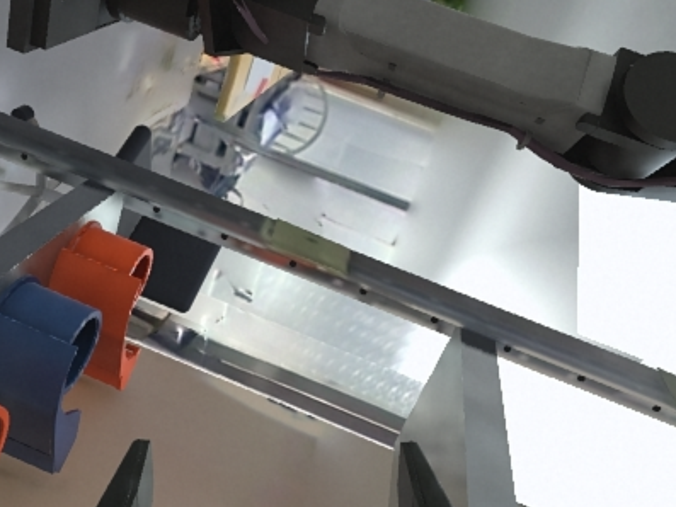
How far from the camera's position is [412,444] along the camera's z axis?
0.128 metres

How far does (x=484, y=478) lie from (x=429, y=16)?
319 mm

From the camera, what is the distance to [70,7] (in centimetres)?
40.1

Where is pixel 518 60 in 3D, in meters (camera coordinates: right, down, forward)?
(0.117, -0.127, 0.451)

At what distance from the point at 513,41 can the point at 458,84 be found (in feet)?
0.150

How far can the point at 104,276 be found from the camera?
565 mm

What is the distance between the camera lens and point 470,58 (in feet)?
1.470

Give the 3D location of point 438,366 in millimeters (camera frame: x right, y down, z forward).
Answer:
(99, 113, 694)

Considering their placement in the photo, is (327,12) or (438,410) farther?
(438,410)

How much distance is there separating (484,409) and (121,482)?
0.483m

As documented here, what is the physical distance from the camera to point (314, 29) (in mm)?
439

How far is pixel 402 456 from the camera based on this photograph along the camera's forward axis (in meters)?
0.128

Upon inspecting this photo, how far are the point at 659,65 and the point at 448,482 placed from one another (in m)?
0.321

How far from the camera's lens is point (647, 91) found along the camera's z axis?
0.433 metres

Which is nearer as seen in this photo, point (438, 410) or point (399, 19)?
point (399, 19)

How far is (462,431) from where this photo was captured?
534 mm

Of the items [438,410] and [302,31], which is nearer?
[302,31]
